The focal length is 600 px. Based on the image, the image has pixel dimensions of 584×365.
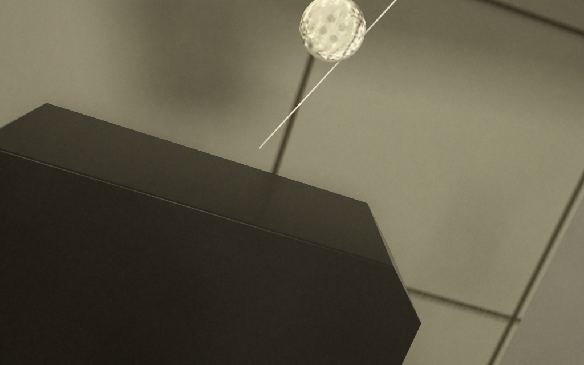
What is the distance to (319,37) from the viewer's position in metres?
0.102

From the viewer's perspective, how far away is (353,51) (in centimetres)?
10.3

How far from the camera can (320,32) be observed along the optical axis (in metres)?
0.102

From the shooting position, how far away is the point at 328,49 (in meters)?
0.103

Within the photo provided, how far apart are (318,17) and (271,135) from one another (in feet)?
0.073

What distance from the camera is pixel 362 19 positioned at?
3.99 inches

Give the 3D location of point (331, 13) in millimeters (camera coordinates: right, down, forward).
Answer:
(7, -29, 101)

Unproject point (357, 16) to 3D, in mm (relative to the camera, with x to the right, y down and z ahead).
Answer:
(11, -28, 101)

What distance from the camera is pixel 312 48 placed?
0.336ft

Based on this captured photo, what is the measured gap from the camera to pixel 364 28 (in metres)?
0.102

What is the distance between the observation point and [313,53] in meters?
0.103

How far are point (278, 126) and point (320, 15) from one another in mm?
21
